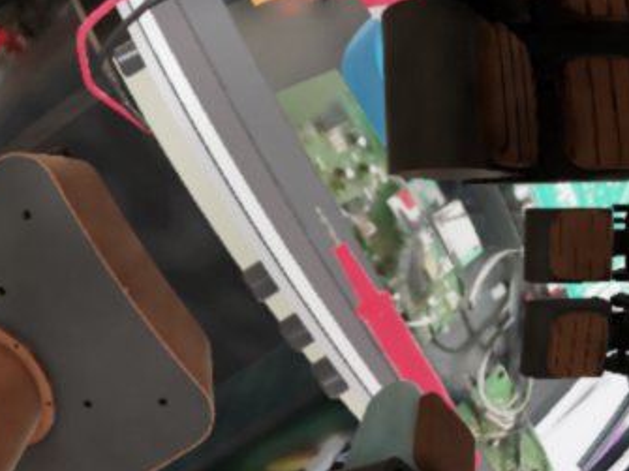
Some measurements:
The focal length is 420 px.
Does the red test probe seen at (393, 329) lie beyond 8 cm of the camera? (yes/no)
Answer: yes
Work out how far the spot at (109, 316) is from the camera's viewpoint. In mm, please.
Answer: about 491 mm
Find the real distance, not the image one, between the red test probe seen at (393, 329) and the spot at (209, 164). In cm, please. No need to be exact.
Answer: about 7 cm
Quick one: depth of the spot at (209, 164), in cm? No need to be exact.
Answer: about 12 cm
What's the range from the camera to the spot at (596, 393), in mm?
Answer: about 254 mm
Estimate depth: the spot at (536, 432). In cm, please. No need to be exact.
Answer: about 25 cm
